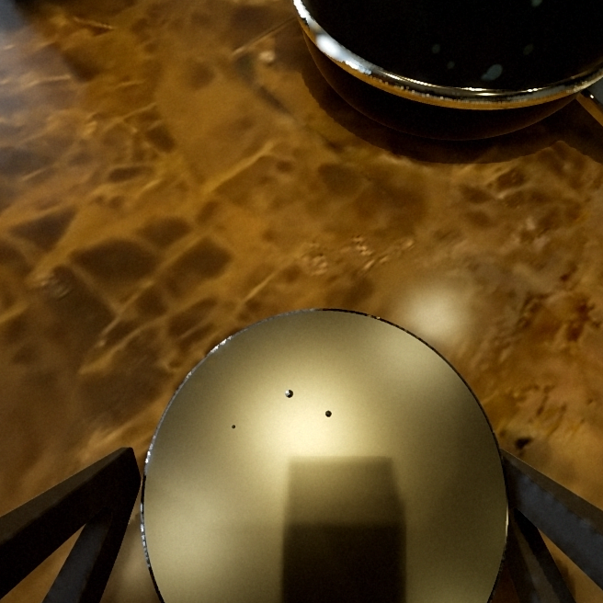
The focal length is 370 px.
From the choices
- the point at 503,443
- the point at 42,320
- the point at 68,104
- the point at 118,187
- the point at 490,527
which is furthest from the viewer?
the point at 68,104

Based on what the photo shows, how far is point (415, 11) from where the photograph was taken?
127mm

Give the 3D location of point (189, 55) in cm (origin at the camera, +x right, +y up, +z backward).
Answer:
(-5.9, 13.2, -20.7)

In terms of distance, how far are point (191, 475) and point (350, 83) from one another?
0.163 meters

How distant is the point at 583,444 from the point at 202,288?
0.154 metres

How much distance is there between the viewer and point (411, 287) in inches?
5.87

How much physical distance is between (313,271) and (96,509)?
0.106m

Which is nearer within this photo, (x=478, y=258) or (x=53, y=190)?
(x=478, y=258)

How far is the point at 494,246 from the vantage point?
15.4 centimetres

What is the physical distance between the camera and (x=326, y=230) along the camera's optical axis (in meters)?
0.161

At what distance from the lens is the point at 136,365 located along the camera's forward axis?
0.468ft

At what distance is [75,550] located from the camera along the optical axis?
8.6 cm

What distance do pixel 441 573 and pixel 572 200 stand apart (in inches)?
6.38

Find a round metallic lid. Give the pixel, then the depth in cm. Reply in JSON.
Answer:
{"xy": [303, 516], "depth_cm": 8.4}

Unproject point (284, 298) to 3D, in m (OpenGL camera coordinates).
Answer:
(-0.006, 0.001, -0.150)

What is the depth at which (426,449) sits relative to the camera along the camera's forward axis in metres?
0.088

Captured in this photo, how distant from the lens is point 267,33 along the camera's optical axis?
0.693 ft

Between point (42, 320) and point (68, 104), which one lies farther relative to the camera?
point (68, 104)
